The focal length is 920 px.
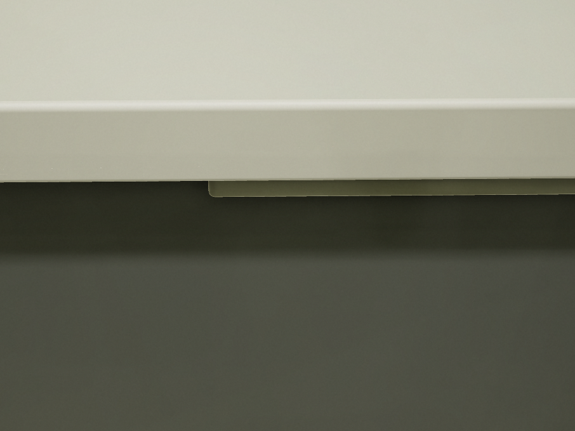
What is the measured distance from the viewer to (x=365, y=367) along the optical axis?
0.38 m

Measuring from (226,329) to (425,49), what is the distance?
0.14m

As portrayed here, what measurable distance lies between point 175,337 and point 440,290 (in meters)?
0.10

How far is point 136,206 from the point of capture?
0.30 metres

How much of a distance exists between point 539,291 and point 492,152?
9.5 cm

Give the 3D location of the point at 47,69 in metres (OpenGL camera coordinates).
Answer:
(-0.069, 0.042, -0.261)

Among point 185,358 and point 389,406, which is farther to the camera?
point 389,406

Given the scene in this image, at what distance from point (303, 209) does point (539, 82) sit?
0.09m

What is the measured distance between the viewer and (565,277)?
0.34 m

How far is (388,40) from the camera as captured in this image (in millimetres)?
277

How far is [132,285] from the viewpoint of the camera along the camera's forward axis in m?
0.33

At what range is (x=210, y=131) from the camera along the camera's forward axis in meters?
0.26

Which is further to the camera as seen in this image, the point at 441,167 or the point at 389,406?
the point at 389,406

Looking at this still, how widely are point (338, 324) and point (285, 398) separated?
5.4 centimetres

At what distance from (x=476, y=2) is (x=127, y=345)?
0.18 metres

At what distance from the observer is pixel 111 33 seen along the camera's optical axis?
10.82 inches

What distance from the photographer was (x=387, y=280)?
33.7 cm

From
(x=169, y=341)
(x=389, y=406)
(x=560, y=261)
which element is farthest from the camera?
(x=389, y=406)

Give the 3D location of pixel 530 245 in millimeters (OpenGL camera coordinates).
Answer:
(86, -11, -327)

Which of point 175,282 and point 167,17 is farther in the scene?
point 175,282

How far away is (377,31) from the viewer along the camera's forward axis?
280 mm

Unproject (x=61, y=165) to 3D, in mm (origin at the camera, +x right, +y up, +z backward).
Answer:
(-66, 15, -265)

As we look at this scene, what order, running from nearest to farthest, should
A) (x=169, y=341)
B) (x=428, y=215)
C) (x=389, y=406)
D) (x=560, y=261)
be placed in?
(x=428, y=215) → (x=560, y=261) → (x=169, y=341) → (x=389, y=406)
